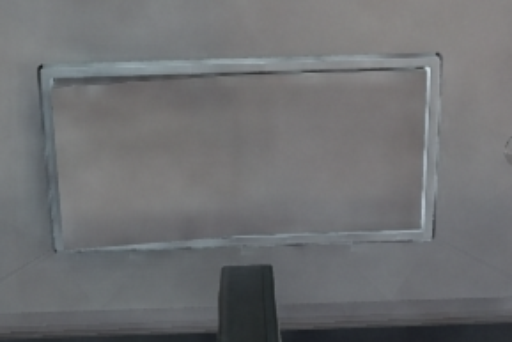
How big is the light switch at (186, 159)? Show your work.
Actual size: about 6.2 cm
Edges: (56, 163), (423, 152)
Apparent size = sqrt((423 - 56)^2 + (163 - 152)^2) = 367 px
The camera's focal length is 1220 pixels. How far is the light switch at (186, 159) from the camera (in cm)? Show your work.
Distance = focal length * actual size / apparent size = 1220 * 6.2 / 367 = 20.6 cm
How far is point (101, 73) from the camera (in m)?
0.201
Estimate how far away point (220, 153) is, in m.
0.206
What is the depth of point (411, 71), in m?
0.202
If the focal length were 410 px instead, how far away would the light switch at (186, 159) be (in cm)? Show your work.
Distance = focal length * actual size / apparent size = 410 * 6.2 / 367 = 6.9 cm
